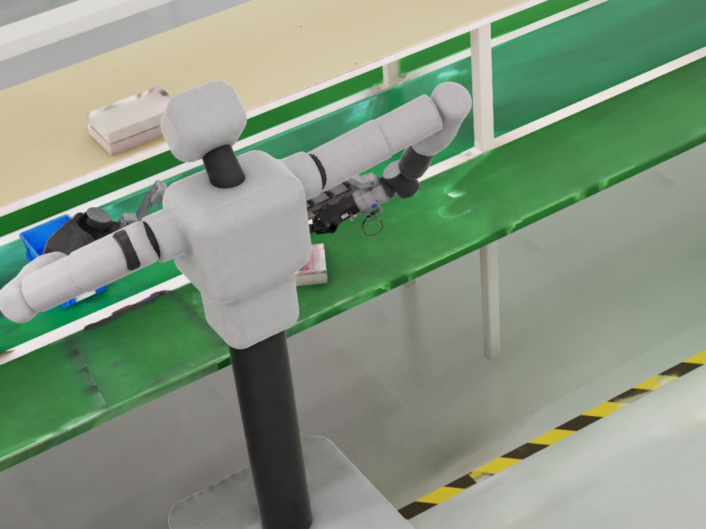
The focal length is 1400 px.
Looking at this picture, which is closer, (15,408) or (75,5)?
(75,5)

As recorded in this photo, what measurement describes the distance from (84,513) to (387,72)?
1.522 meters

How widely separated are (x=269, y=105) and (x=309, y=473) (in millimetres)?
951

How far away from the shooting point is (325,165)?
291.7 centimetres

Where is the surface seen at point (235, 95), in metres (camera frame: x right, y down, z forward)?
(-0.231, -0.333, 2.748)

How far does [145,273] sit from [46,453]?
2.921ft

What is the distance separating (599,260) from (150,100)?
189.1cm

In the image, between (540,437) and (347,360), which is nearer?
(540,437)

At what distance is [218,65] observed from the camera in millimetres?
3455

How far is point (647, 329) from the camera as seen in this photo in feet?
14.055

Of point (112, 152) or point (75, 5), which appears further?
point (112, 152)

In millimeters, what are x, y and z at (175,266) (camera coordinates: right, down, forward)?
(-443, 6, 3486)

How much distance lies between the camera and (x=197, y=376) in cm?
317.6

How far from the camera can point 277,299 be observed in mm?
2959

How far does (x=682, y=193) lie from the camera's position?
190.19 inches

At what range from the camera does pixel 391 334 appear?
172.08 inches

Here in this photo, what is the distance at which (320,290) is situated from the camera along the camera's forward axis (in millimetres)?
3360
